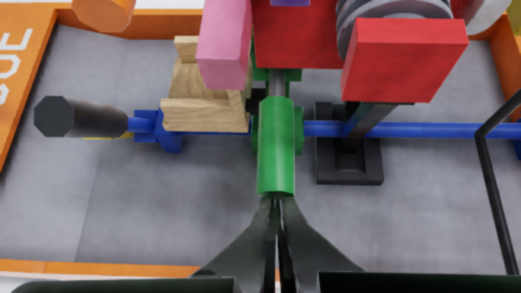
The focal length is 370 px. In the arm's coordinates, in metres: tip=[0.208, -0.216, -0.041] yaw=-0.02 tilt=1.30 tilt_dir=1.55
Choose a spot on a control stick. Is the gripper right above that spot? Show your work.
Control stick: pixel (93, 116)
Spot straight below the gripper: (275, 199)
Gap right in the picture ≈ -0.071 m
Gap up in the picture ≈ 0.029 m
Picture right, in the arm's axes = (cos(yaw), sin(yaw)) = (cos(-0.02), sin(-0.02)) = (1.000, -0.020)
Picture up, in the arm's axes = (-sin(yaw), cos(yaw)) = (0.020, 1.000)
Move = gap right × picture right + gap up × picture up = -0.071 × (1.000, -0.020) + 0.029 × (0.020, 1.000) = (-0.070, 0.030) m
Goal = tip + move = (0.208, -0.216) + (-0.070, 0.030) = (0.138, -0.186) m
Distance to move = √((-0.070)² + 0.030²) = 0.076 m
Lined up (within 0.02 m)? 0.076 ≥ 0.02, so no
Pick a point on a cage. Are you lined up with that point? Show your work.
Cage: pixel (505, 109)
Spot straight below the gripper: (275, 199)
Gap right in the picture ≈ 0.077 m
Gap up in the picture ≈ 0.018 m
Picture right, in the arm's axes = (cos(yaw), sin(yaw)) = (cos(-0.02), sin(-0.02)) = (1.000, -0.020)
Picture up, in the arm's axes = (-sin(yaw), cos(yaw)) = (0.020, 1.000)
Move = gap right × picture right + gap up × picture up = 0.077 × (1.000, -0.020) + 0.018 × (0.020, 1.000) = (0.077, 0.016) m
Goal = tip + move = (0.208, -0.216) + (0.077, 0.016) = (0.285, -0.200) m
Distance to move = √(0.077² + 0.016²) = 0.079 m
Lined up (within 0.02 m)? 0.079 ≥ 0.02, so no
